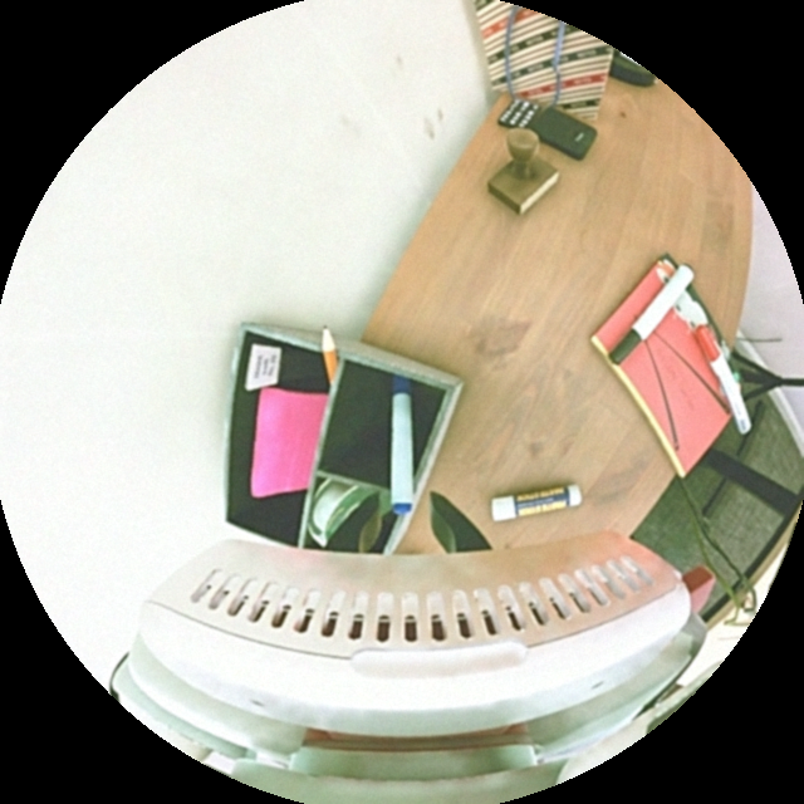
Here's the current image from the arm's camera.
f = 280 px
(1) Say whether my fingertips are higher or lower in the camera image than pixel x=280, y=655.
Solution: In the camera image, the fingertips appear higher than pixel x=280, y=655.
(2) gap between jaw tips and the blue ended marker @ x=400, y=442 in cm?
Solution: 4.3 centimetres in a straight line.
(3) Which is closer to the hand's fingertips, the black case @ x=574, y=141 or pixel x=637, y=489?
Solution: That's pixel x=637, y=489.
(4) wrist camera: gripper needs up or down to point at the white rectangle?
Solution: Up from the camera's view.
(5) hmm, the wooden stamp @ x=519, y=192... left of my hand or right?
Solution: Right, judging by the image.
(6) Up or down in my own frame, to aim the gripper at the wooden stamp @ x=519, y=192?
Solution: You'd move up.
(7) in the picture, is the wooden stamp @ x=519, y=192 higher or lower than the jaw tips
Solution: The wooden stamp @ x=519, y=192 is higher in the picture.
